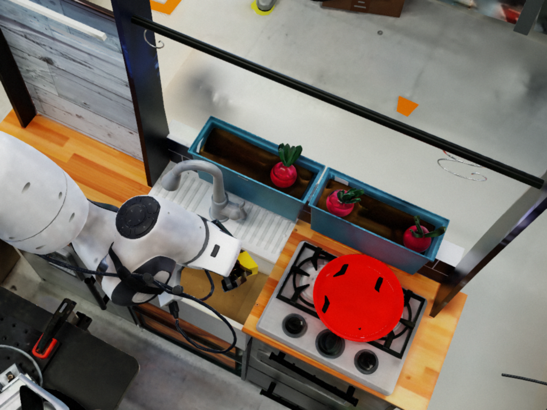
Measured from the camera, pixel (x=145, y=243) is 3 ft away.
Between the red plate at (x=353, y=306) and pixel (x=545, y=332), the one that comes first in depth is the red plate at (x=353, y=306).
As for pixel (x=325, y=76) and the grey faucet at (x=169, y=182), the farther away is pixel (x=325, y=76).
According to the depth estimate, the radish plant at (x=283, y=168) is 4 ft from the camera.
